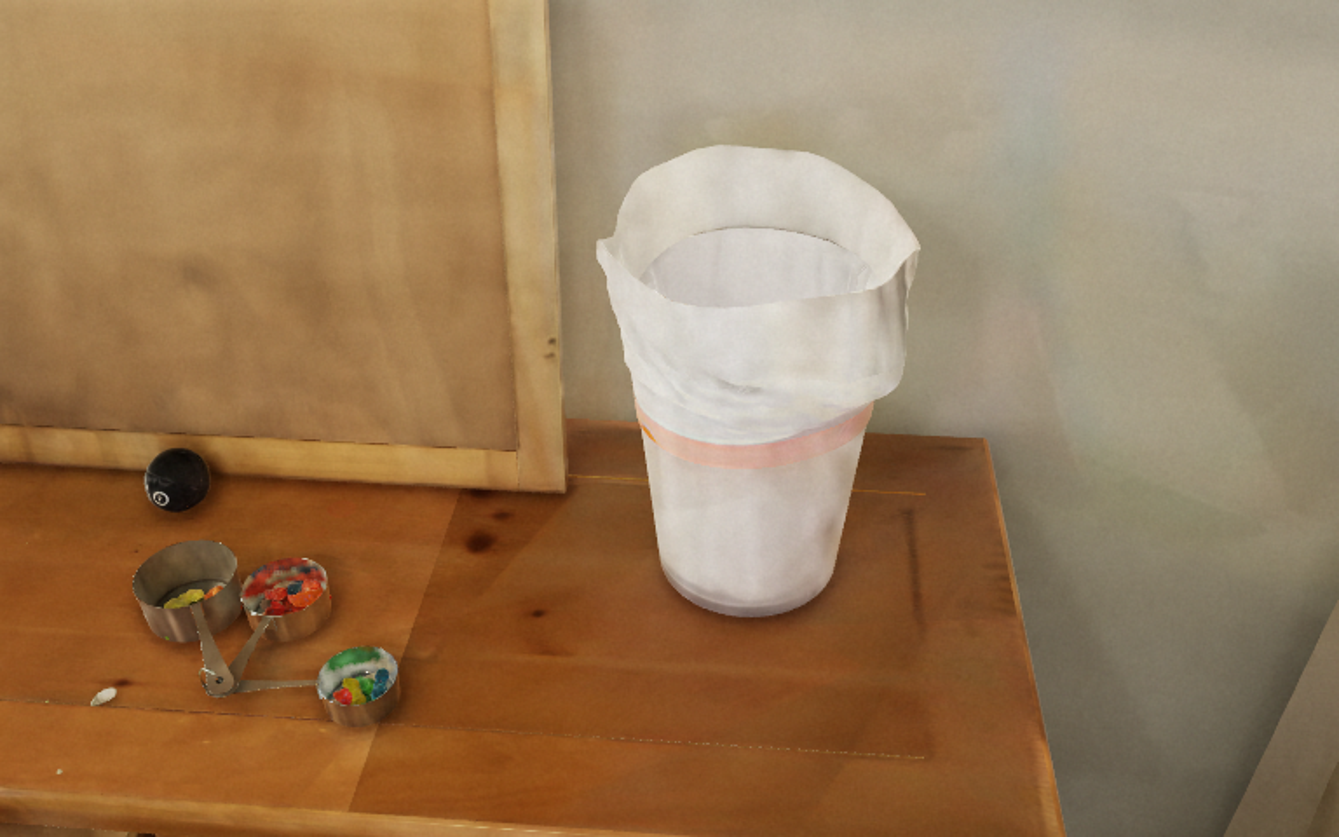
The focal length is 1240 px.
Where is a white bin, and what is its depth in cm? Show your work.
Pixel: (734, 302)
Opposite edges: (736, 146), (827, 582)
Size in pixels = √((827 − 736)² + (582 − 146)²) = 445 px
True size ≈ 36.9 cm
Depth = focal length × true size / size in pixels = 1240 × 36.9 / 445 = 102.8 cm
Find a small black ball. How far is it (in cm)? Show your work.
Pixel: (183, 468)
Opposite edges: (145, 480), (210, 480)
Size in pixels = 210 − 145 = 65 px
True size ≈ 5.7 cm
Depth = focal length × true size / size in pixels = 1240 × 5.7 / 65 = 108.7 cm
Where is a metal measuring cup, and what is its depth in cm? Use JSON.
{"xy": [187, 571], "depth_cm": 107.6}
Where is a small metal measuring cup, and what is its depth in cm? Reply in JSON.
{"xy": [325, 682], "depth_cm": 97.0}
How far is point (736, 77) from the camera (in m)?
1.074
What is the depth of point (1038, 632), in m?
1.427
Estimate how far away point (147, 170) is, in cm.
105.4
